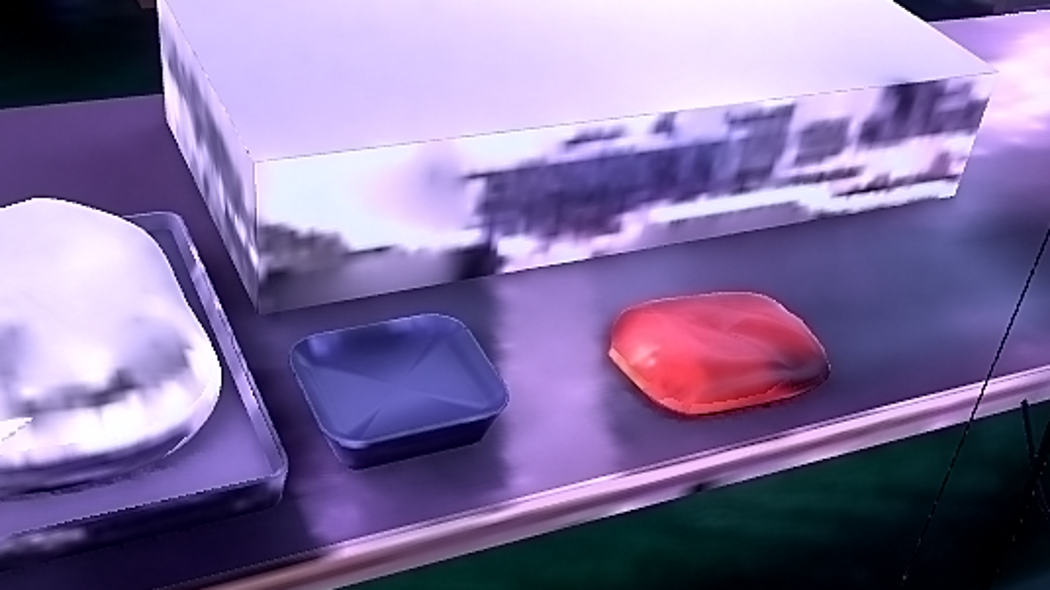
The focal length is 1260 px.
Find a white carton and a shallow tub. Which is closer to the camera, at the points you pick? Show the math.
White carton: at (522, 81), depth ~ 76.8 cm
Shallow tub: at (459, 393), depth ~ 65.4 cm
Comparison: 65.4 < 76.8
Closer to the camera: shallow tub
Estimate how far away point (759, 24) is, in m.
0.88
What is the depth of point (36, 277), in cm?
61.3
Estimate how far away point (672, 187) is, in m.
0.80
